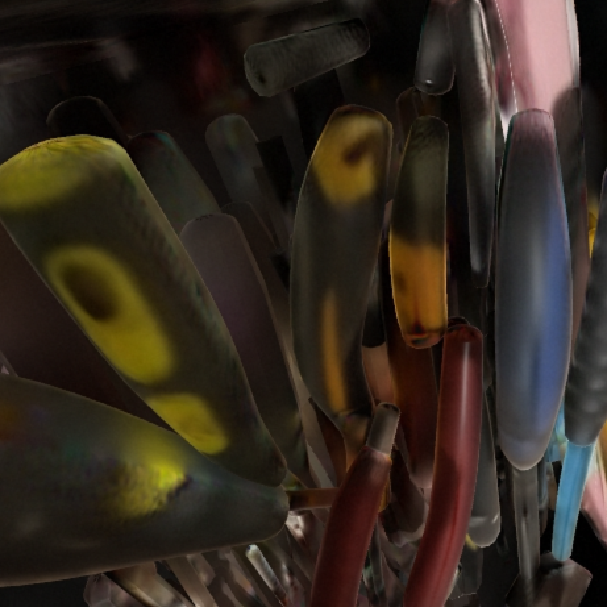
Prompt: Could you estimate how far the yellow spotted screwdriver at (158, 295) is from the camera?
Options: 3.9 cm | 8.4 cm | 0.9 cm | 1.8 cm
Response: 8.4 cm

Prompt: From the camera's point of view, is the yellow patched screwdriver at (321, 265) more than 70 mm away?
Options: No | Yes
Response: Yes

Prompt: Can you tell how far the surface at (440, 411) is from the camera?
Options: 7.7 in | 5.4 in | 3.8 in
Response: 5.4 in

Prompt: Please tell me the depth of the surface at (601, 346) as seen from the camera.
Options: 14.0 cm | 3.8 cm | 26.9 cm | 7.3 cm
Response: 14.0 cm

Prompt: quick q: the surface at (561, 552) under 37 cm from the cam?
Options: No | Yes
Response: Yes

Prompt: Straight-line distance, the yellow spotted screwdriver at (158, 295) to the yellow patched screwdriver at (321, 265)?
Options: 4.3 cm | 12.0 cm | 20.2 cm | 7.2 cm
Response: 4.3 cm

